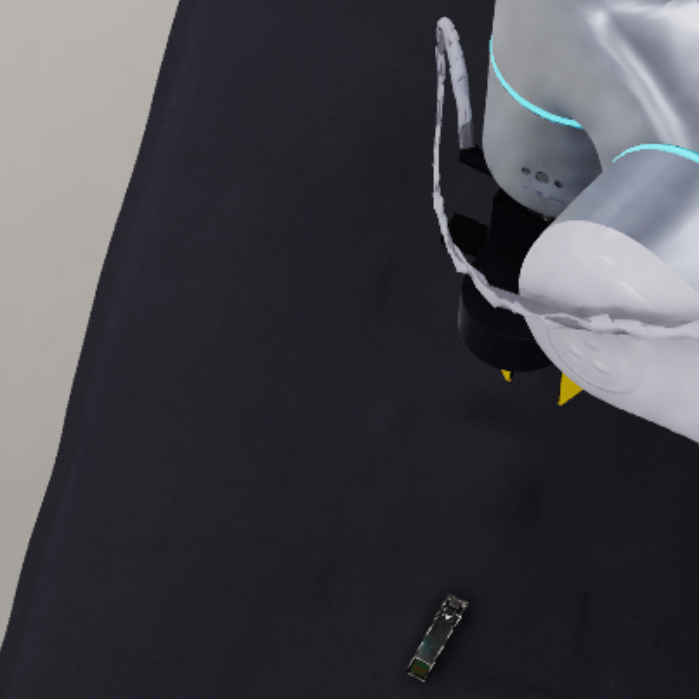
the silver optical module at (448, 618) distance from viewpoint	1.52 metres
lens-to-spot at (320, 692) distance	1.51 metres
camera range to the spot at (382, 545)	1.55 metres
the spot at (491, 673) depth (from camera)	1.51 metres
the spot at (670, 335) camera depth	1.04 metres
distance camera to the spot at (184, 436)	1.60 metres
